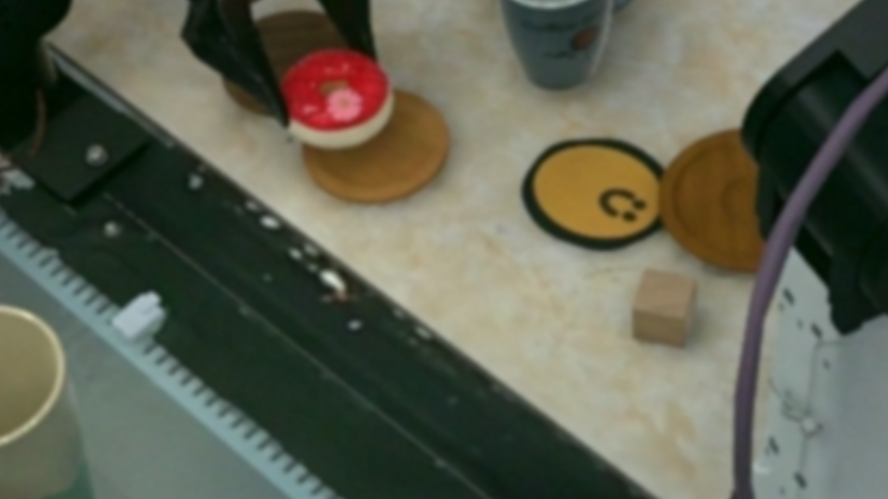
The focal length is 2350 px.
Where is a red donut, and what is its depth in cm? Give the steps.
Pixel: (349, 95)
Opposite edges: (288, 106), (390, 89)
Size in the image = sqrt((390 - 288)**2 + (106 - 89)**2) = 103 px
True size ~ 6.1 cm
Distance from the camera = focal length * true size / size in the image = 2350 * 6.1 / 103 = 139.2 cm
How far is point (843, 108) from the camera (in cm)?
87.6
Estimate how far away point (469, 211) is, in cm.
140.3
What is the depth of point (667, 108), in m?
1.43
